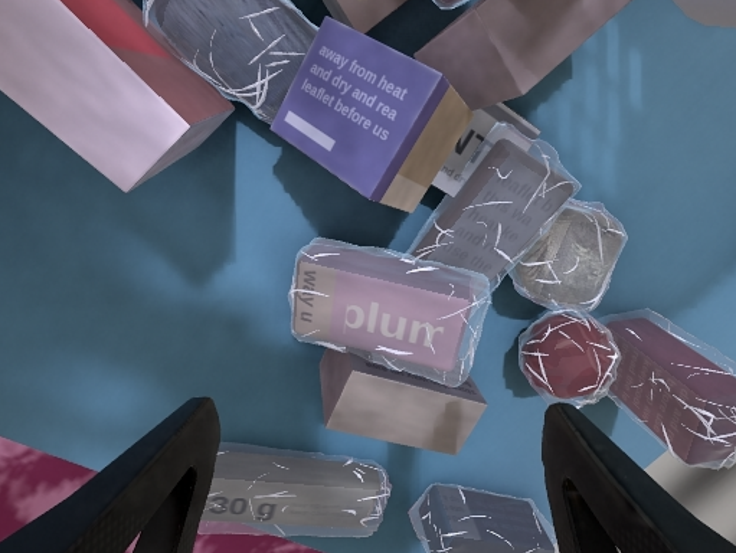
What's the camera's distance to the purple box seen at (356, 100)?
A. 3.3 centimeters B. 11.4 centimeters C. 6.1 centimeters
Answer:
B
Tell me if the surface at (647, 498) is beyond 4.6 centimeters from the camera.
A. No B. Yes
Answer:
B
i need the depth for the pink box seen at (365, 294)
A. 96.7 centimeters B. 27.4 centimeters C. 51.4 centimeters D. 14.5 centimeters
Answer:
D
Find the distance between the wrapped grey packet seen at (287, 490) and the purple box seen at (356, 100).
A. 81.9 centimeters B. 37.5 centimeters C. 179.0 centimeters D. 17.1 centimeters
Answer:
D
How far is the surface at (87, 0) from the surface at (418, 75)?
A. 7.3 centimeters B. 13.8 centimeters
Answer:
A
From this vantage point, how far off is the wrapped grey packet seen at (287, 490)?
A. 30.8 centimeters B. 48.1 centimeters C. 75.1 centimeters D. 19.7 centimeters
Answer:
D
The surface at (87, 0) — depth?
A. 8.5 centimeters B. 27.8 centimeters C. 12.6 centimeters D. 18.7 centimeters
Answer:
A
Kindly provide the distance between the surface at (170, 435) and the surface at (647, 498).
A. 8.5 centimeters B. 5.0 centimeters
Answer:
A
